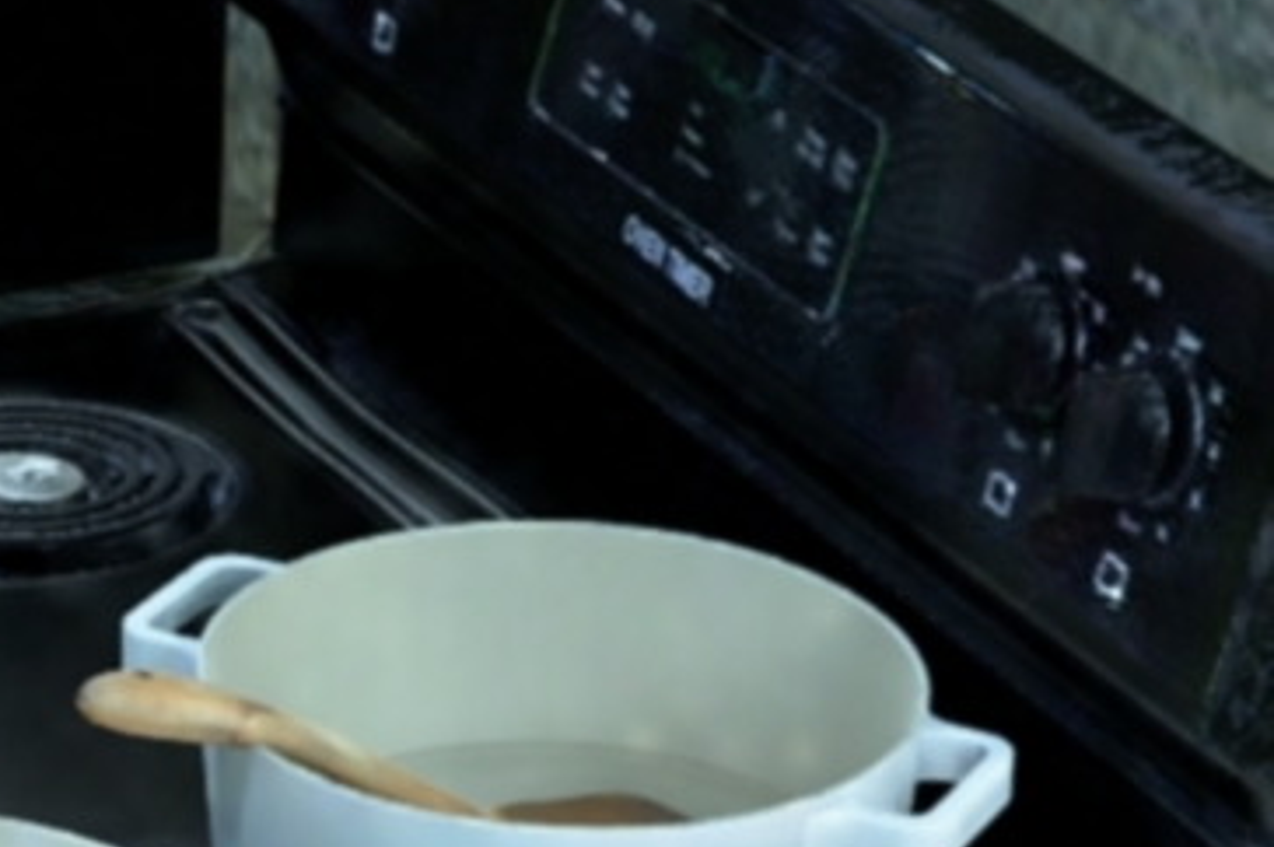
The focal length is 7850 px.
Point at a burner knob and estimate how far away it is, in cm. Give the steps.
Position in the image: (995, 348)
Endpoints: (998, 405), (1029, 280)
Size in pixels = sqrt((1029 - 998)^2 + (405 - 280)^2) = 129 px
Physical size: about 4.4 cm
Distance from the camera = focal length * physical size / size in pixels = 7850 * 4.4 / 129 = 267.8 cm
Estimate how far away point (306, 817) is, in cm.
257.2
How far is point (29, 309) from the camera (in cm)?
337.6
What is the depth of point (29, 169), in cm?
333.3
